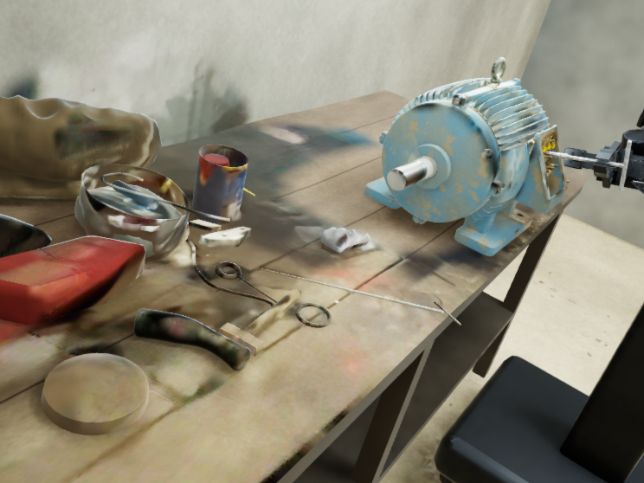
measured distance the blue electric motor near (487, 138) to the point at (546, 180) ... 17.8 centimeters
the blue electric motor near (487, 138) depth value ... 127.9 centimeters
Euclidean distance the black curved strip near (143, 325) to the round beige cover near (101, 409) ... 16.4 centimeters
